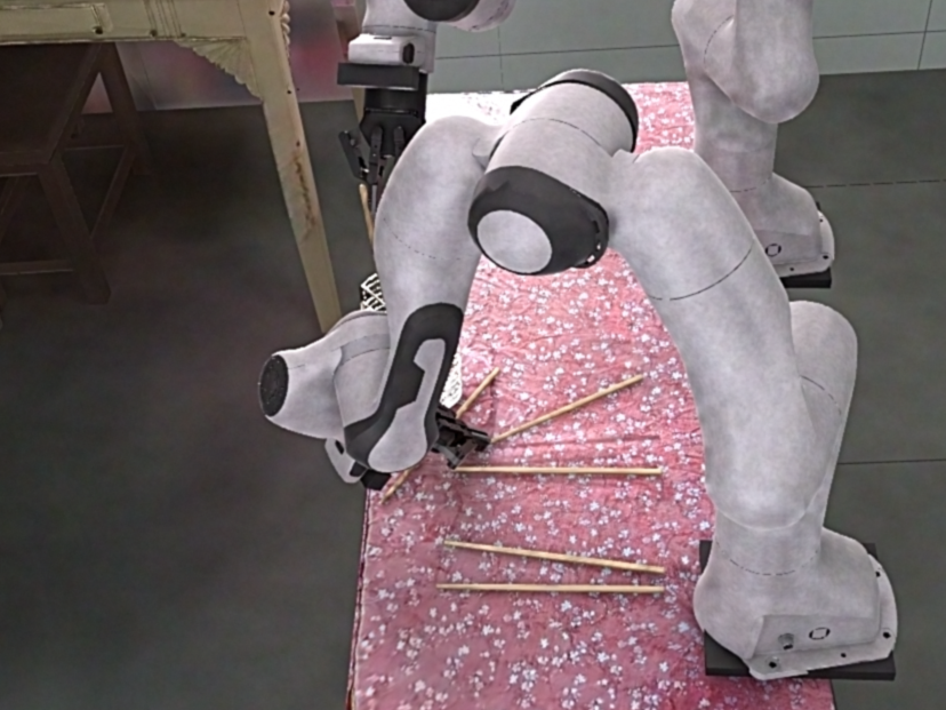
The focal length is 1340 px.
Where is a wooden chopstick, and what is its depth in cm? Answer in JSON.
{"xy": [561, 589], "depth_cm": 155.7}
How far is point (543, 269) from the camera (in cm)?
113.0
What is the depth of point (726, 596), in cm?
144.0
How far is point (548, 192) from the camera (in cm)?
109.7
